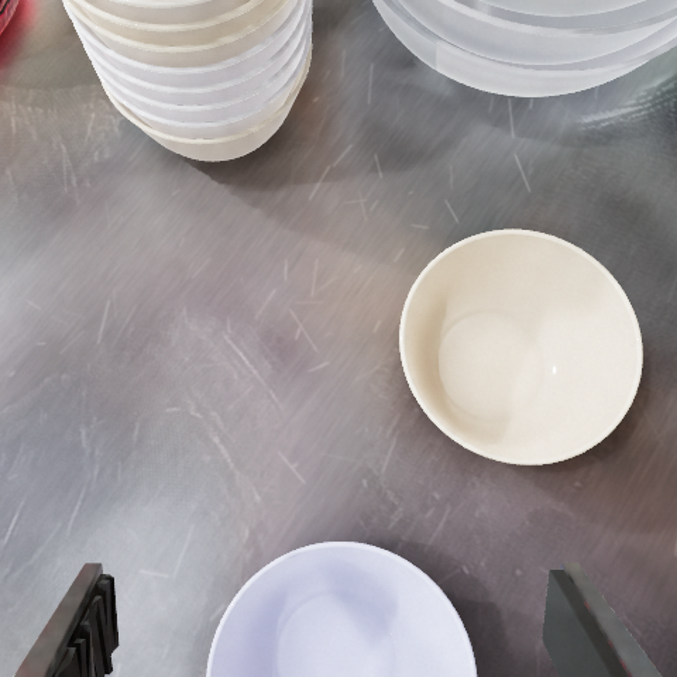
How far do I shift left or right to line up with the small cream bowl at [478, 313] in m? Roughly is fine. I'd say 0.07 metres right.
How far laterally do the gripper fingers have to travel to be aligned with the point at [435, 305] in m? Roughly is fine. Looks like 0.05 metres right.
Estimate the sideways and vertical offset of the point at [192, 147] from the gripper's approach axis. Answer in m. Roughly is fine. To center the point at [192, 147] on the tool axis, the gripper moves 0.05 metres left and 0.10 metres up.
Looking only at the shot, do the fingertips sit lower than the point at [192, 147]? Yes.
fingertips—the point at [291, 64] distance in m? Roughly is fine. Around 0.20 metres, I'd say.
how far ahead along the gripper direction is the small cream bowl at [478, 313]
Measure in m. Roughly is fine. Estimated 0.17 metres.
